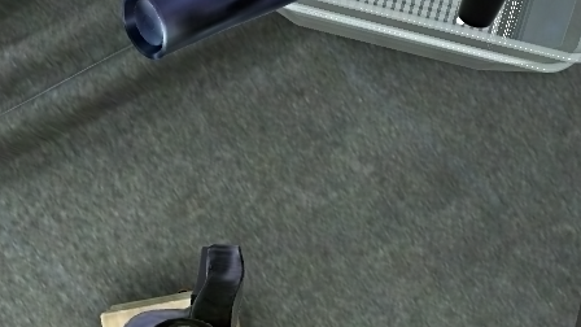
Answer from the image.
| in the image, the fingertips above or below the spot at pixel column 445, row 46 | Below |
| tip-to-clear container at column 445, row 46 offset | Right: 19 mm; up: 43 mm; forward: 65 mm |
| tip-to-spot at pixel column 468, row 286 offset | Right: 50 mm; down: 59 mm; forward: 118 mm |
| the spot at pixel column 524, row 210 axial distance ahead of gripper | 125 mm |
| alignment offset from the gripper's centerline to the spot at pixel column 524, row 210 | Right: 70 mm; down: 29 mm |
